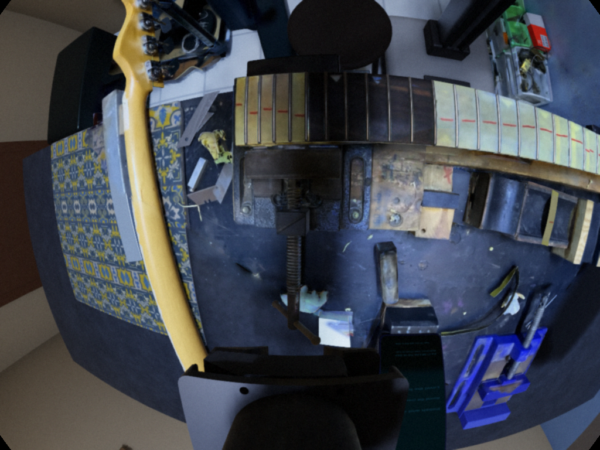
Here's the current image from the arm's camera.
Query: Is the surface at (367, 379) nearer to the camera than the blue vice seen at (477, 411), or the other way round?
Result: The surface at (367, 379) is closer.
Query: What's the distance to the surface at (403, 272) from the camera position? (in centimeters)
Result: Depth: 28.7 centimeters.
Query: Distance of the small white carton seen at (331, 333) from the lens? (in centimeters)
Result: Roughly 30.2 centimeters.
